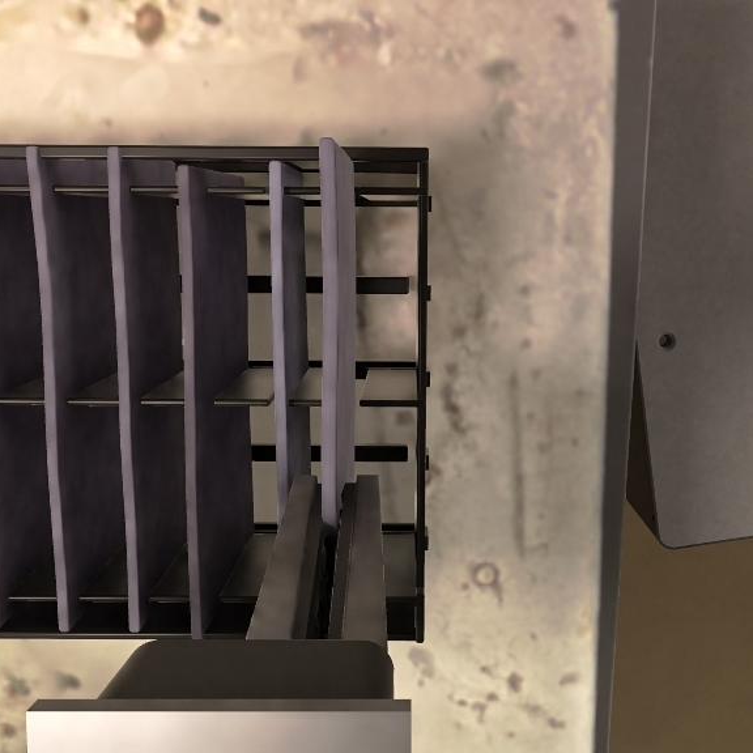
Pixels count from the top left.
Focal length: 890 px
By how much should the gripper move forward to bring its tips level with the flat purple-gray slat?
[A] 10.3 cm
[B] 5.2 cm
B

Report the horizontal and vertical correction that brings the gripper in line with the flat purple-gray slat.
[A] left: 3.2 cm, up: 1.2 cm
[B] right: 3.2 cm, up: 1.2 cm
A

